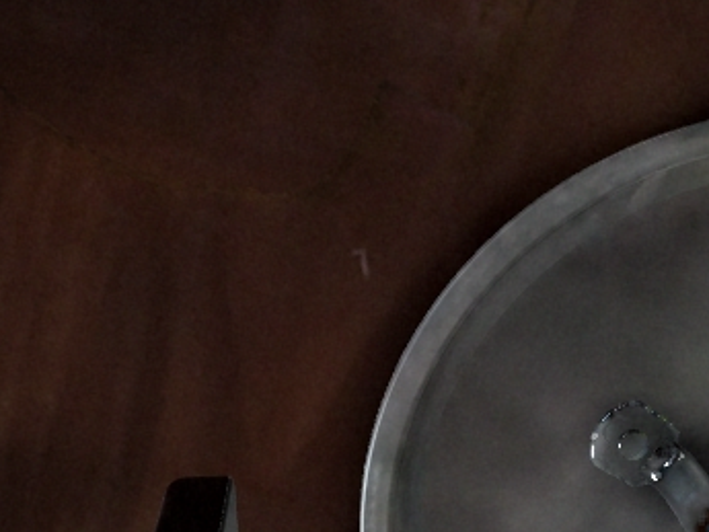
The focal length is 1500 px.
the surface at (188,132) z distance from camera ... 323 millimeters.
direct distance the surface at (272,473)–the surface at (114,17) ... 109 millimeters.
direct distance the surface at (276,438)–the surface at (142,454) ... 31 millimeters.
